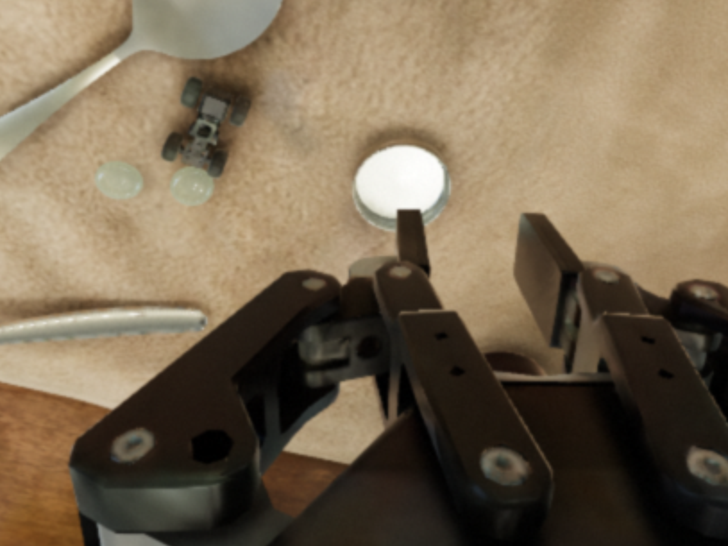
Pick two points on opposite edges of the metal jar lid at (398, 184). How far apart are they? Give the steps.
Real size ≈ 4.3 cm
Edge pixels: (352, 184), (450, 184)
Size in pixels = 450 - 352 = 98 px
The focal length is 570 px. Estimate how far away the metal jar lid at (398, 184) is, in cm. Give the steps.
Depth = focal length × real size / size in pixels = 570 × 4.3 / 98 = 25.0 cm
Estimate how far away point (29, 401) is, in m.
0.31
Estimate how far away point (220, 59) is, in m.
0.23
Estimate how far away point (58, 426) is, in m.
0.32
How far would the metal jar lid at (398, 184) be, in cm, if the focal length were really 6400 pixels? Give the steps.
Depth = focal length × real size / size in pixels = 6400 × 4.3 / 98 = 280.8 cm
